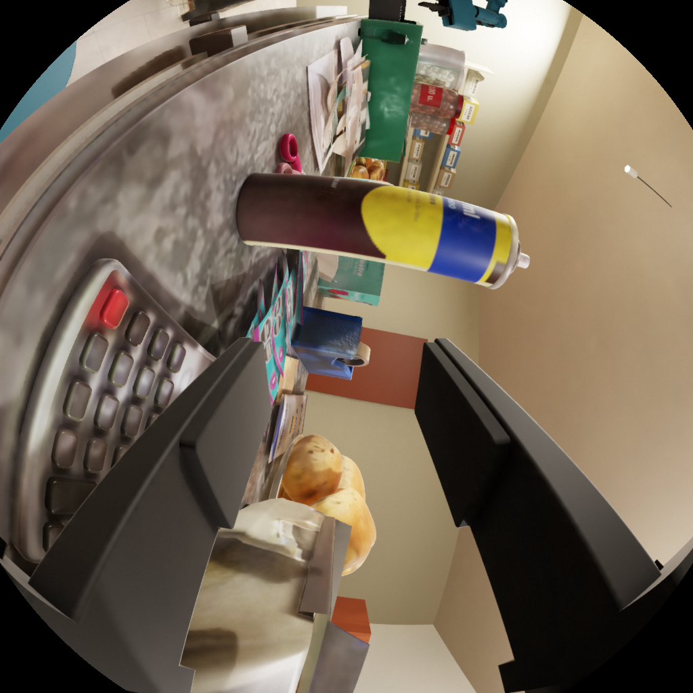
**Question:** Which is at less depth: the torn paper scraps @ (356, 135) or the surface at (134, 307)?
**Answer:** the surface at (134, 307)

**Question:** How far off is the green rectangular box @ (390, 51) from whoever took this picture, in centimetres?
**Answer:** 33 cm

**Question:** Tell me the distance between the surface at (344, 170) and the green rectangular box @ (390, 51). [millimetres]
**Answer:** 292 mm

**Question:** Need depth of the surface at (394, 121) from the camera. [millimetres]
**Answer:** 489 mm

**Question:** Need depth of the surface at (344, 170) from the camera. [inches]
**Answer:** 18 in

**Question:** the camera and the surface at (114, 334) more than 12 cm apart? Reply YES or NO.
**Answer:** NO

